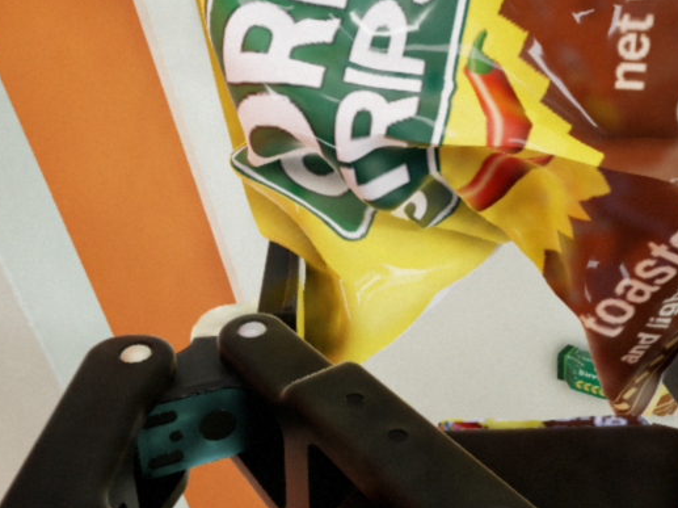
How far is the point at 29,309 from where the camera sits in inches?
7.19

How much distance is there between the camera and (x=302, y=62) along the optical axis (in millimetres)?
107

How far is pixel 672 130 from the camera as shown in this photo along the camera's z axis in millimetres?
100

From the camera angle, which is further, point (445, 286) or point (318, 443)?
point (445, 286)

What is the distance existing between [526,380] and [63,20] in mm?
564

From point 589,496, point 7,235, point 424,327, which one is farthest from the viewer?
point 424,327

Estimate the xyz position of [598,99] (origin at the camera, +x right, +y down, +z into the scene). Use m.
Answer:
(0.037, -0.022, 0.103)

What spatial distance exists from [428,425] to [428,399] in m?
0.753

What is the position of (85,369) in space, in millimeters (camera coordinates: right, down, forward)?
(-38, 17, 108)

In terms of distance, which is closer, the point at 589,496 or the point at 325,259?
the point at 589,496

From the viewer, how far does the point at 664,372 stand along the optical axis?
138 mm

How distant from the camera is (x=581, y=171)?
0.098 metres

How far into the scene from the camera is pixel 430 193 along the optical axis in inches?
5.01

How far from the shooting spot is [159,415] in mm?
112

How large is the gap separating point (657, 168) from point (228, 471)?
0.611 m

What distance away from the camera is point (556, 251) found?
121 mm

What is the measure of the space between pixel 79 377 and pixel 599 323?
8.2 cm

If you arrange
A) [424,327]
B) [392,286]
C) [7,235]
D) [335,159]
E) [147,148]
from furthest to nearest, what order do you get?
[424,327], [147,148], [7,235], [392,286], [335,159]

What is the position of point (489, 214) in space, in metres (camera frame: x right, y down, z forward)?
(0.026, -0.007, 0.124)

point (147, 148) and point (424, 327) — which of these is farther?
point (424, 327)

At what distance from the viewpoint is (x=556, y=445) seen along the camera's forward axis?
0.314 feet

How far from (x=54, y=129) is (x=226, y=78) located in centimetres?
40.5
